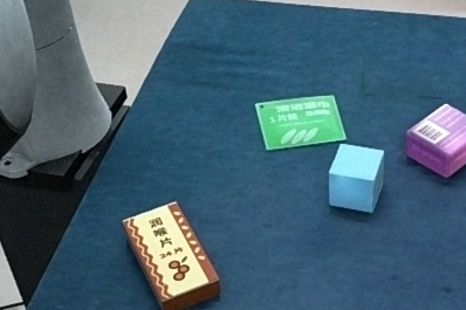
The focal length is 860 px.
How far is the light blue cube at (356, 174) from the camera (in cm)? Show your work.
Physical span ≈ 6.7 cm
Endpoints: (350, 209), (361, 147)
Apparent span = √((361 − 350)² + (209 − 147)²) = 63 px
Distance = focal length × physical span ÷ apparent span = 860 × 6.7 ÷ 63 = 91.5 cm
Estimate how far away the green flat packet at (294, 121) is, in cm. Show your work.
Physical span ≈ 9.6 cm
Endpoints: (261, 126), (339, 116)
Apparent span = √((339 − 261)² + (126 − 116)²) = 79 px
Distance = focal length × physical span ÷ apparent span = 860 × 9.6 ÷ 79 = 104.5 cm
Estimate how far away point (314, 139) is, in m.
1.013
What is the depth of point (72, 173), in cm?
97.1
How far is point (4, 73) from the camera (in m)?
0.284
